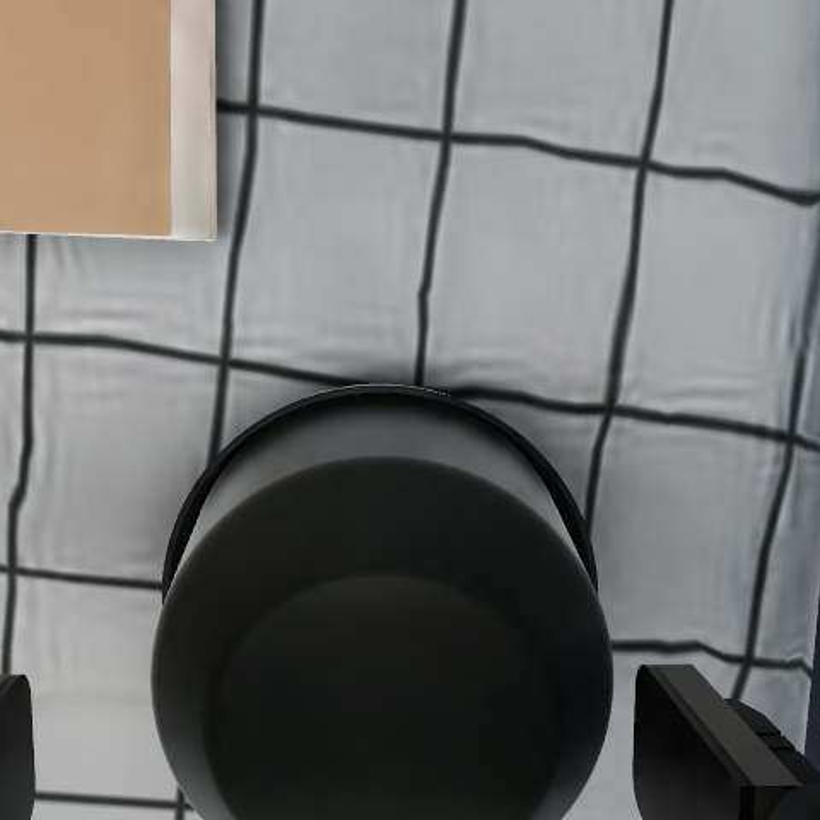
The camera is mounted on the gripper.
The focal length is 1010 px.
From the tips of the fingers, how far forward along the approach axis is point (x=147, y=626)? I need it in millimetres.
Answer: 58 millimeters
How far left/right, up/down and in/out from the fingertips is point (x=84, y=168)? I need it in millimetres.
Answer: left by 46 millimeters; up by 84 millimeters; forward by 48 millimeters
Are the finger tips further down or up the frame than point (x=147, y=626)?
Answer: down
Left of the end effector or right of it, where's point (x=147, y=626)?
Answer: left
